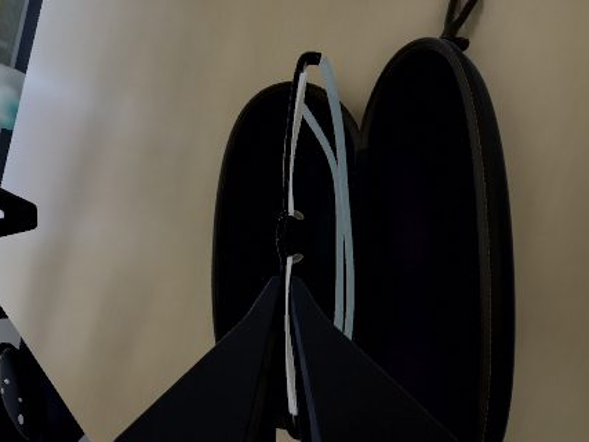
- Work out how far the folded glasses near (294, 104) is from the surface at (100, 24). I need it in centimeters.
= 38.1
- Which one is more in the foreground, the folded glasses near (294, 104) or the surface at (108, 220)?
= folded glasses near (294, 104)
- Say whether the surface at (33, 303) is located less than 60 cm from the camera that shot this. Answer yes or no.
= Yes
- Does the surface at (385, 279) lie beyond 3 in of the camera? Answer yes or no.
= Yes
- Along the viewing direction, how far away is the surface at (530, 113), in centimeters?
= 12.7
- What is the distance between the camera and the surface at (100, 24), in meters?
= 0.333
